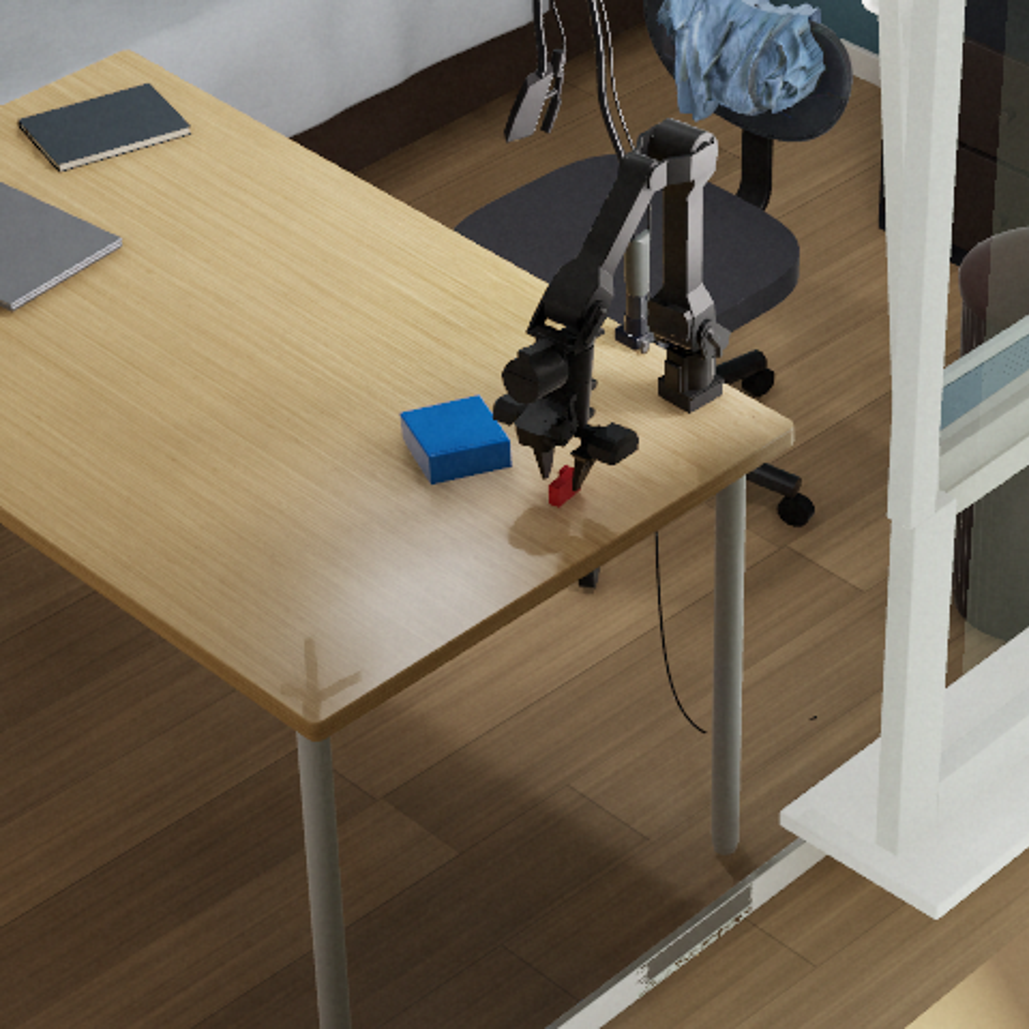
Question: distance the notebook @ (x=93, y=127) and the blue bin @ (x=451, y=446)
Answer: 1.01 m.

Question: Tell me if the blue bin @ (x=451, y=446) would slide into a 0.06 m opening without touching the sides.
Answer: No.

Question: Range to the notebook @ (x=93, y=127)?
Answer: 5.17 m.

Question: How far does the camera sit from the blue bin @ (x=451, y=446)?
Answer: 4.49 m.

